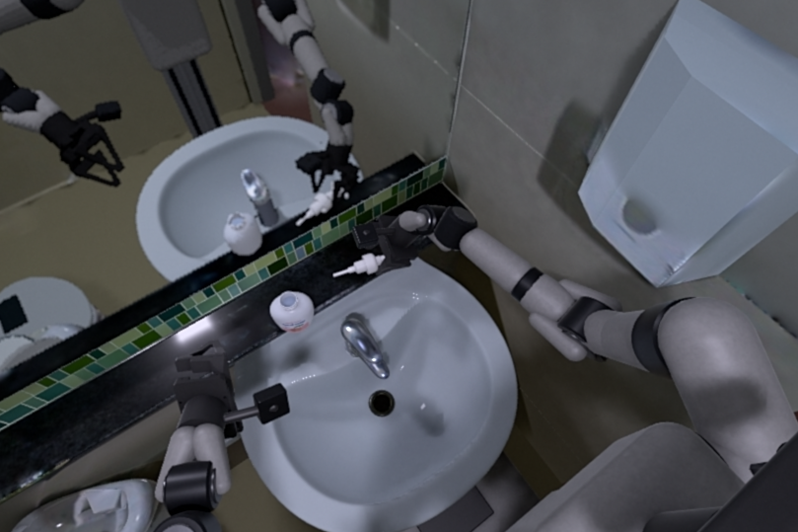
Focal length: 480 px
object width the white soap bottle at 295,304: 8.5 centimetres
